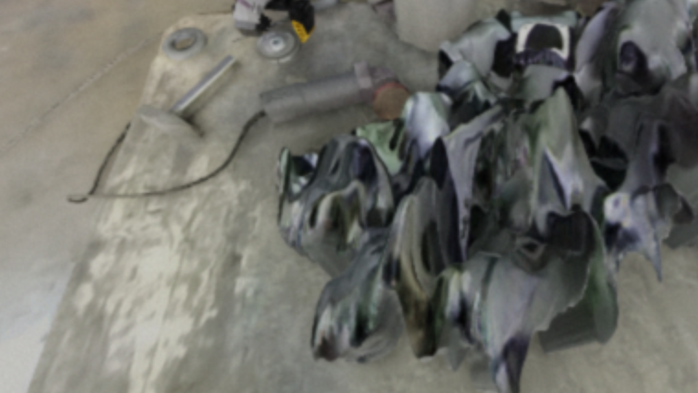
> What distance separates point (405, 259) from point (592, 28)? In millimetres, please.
Around 487mm.
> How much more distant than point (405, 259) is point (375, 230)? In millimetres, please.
Roughly 118mm farther from the camera.
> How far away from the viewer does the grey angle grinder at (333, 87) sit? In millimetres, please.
Estimated at 690mm.
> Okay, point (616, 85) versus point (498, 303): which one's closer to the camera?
Point (498, 303), I think.
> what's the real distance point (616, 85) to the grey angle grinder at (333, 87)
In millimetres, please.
Around 468mm, point to point.
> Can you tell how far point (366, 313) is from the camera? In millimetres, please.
It's about 306mm away.
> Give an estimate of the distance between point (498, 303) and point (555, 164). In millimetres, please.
It comes to 148mm.
